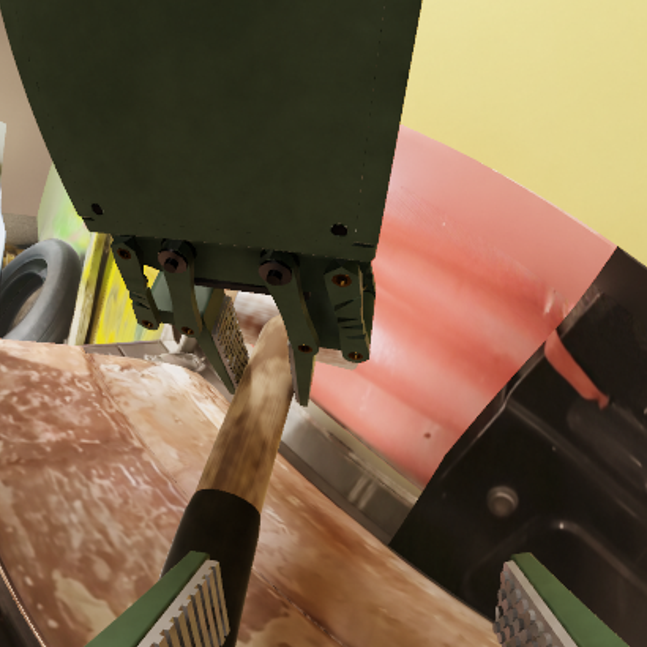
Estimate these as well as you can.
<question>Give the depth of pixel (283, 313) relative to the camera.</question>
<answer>13.7 centimetres</answer>
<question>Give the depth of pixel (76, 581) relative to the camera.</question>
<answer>15.2 centimetres</answer>
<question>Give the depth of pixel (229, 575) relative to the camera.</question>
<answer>11.5 centimetres</answer>
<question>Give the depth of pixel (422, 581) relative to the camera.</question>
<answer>32.5 centimetres</answer>
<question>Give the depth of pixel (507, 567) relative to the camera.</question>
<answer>6.9 centimetres</answer>
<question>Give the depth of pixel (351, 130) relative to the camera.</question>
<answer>7.1 centimetres</answer>
